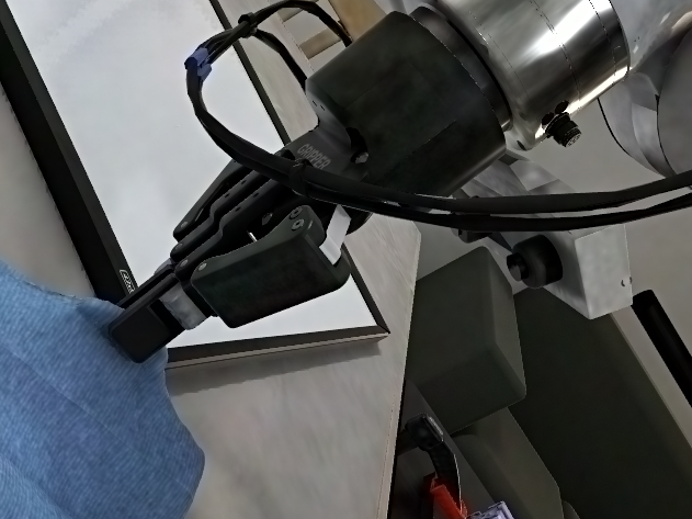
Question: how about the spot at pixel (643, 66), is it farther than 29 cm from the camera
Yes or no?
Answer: yes

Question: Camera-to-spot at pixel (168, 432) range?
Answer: 42.1 cm

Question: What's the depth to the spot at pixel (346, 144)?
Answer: 38.9 cm

